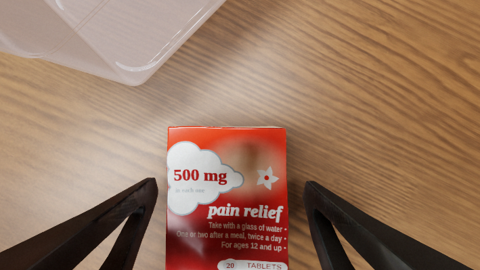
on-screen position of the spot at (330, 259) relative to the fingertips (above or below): Below
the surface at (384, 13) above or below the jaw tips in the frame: Above
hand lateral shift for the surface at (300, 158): Right by 5.3 cm
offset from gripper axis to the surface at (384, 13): Right by 11.6 cm, then up by 10.1 cm
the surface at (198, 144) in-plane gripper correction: Left by 1.7 cm, then up by 2.6 cm
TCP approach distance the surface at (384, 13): 7.3 cm
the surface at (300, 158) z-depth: 12.2 cm
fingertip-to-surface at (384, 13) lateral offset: Right by 11.6 cm
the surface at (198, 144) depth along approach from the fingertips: 0.8 cm
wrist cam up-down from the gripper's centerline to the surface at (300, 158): Up by 0.3 cm
